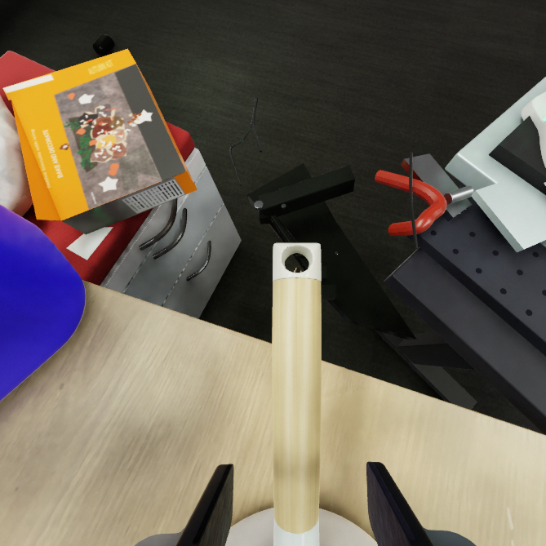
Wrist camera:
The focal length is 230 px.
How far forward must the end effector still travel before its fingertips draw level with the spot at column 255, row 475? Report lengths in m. 0.075m.
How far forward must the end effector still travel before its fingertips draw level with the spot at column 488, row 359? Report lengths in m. 0.091m.
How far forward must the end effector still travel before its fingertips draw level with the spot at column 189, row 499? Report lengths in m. 0.073m.
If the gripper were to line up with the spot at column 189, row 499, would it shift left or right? Left.
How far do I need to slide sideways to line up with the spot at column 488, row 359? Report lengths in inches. 6.2in right.
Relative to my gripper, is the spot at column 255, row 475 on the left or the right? Left.
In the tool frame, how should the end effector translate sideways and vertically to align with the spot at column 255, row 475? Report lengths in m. 0.030m left, 0.043m down.
